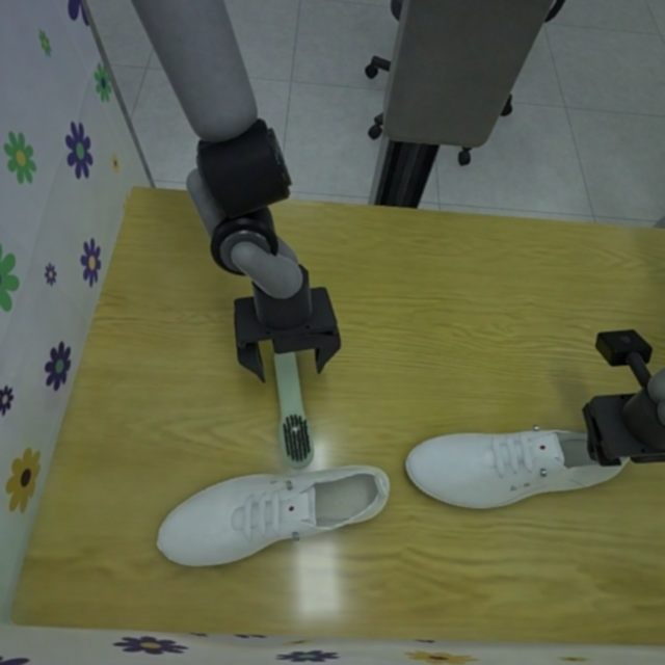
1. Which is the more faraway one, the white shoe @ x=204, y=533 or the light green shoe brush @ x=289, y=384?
The light green shoe brush.
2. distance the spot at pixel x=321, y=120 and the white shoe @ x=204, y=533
176 cm.
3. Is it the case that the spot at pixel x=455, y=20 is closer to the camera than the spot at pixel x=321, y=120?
Yes.
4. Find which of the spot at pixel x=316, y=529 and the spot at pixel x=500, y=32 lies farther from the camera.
The spot at pixel x=500, y=32.
